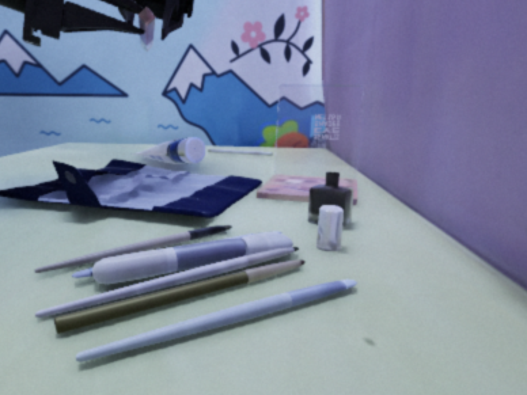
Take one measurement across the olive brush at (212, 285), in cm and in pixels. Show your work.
Physical size ~ 13.9 cm
Endpoints: (55, 325), (303, 263)
Apparent size = sqrt((303 - 55)**2 + (325 - 263)**2) = 256 px
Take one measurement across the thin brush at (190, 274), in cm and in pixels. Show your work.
Physical size ~ 15.6 cm
Endpoints: (35, 314), (298, 248)
Apparent size = sqrt((298 - 35)**2 + (314 - 248)**2) = 271 px
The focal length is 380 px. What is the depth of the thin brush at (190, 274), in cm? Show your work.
Distance = focal length * physical size / apparent size = 380 * 15.6 / 271 = 21.9 cm
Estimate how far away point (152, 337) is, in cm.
15.9
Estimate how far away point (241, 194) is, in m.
0.407
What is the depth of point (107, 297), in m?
0.193
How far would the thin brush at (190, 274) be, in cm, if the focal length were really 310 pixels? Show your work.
Distance = focal length * physical size / apparent size = 310 * 15.6 / 271 = 17.8 cm
